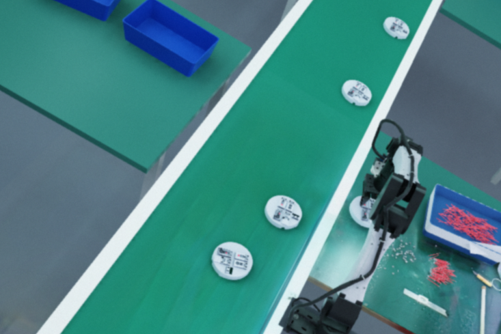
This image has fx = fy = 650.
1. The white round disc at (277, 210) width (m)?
0.10 m.
